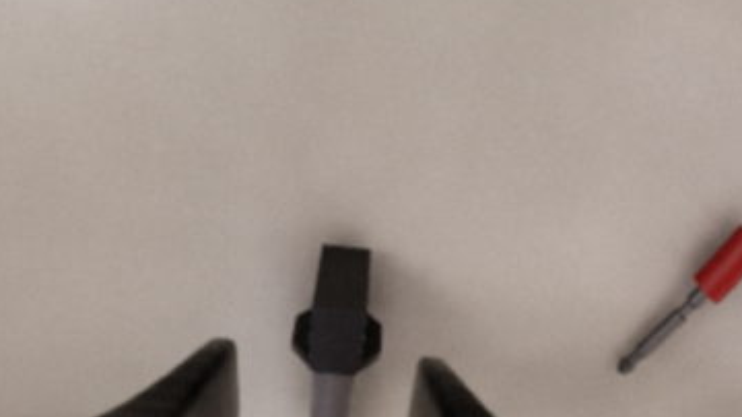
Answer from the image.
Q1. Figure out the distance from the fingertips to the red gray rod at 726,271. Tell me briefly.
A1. That's about 13.0 cm.

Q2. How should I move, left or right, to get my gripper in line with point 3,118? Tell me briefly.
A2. Going by the photo, left.

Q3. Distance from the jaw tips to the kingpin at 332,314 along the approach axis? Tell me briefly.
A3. 1.7 cm forward.

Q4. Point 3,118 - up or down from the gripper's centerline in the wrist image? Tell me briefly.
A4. In the picture, up.

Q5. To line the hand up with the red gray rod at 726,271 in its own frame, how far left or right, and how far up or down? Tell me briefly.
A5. Move 12.6 cm right and 1.4 cm up.

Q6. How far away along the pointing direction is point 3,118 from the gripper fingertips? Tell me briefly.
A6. Roughly 4.4 cm ahead of the tips.

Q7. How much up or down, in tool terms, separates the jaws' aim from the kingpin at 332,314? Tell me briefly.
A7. Go 0.8 cm up.

